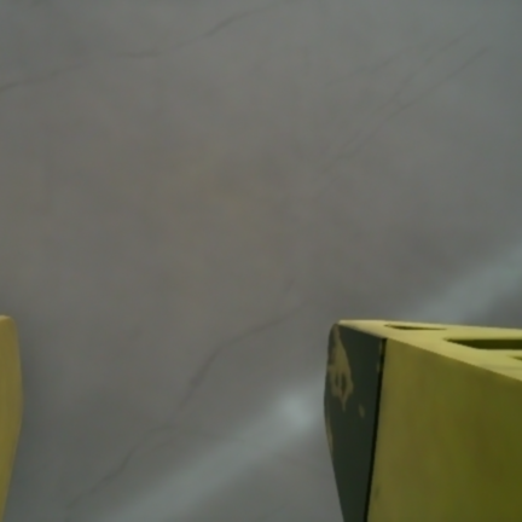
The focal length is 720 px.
Where does the spot at (261, 148) sit, left or right, with respect to the gripper?
Right, I think.
How far away does the spot at (233, 62) sit from the point where this was shot?
Close to 11.9 centimeters.
gripper axis vs the spot at (233, 62): inside 1.6 centimeters? Reply YES or NO.
NO
What's the gripper-frame vertical offset between the gripper's line and the spot at (261, 148)?
I'd say 1.9 centimeters up.
